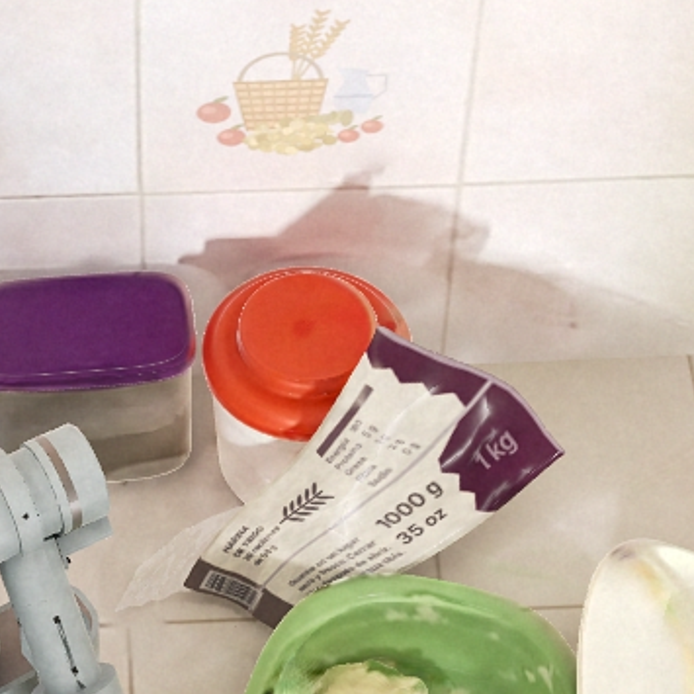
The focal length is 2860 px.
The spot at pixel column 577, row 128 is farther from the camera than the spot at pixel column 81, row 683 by 0.34 meters.
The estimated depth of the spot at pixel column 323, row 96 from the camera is 1.77 meters.
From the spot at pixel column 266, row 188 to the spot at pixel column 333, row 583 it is 0.26 meters.
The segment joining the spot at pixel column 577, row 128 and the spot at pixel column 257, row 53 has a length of 0.22 meters.
